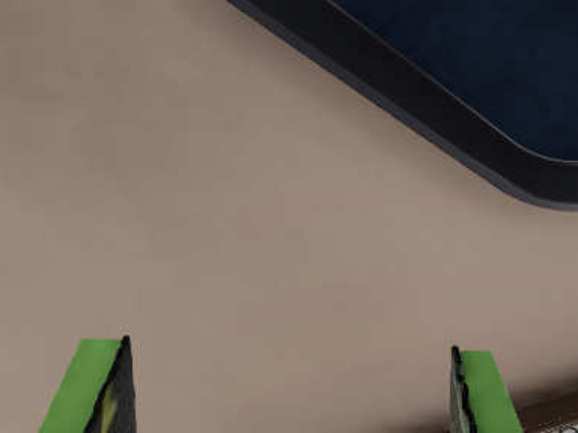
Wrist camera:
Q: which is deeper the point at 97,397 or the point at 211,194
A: the point at 211,194
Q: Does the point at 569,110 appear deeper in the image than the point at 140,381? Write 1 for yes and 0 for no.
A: 0
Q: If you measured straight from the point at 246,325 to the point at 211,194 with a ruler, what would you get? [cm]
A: 6.7 cm
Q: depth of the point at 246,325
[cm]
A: 36.6 cm
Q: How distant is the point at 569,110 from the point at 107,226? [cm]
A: 16.4 cm
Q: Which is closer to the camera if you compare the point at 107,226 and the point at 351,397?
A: the point at 107,226
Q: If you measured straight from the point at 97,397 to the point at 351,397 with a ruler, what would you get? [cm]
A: 28.7 cm
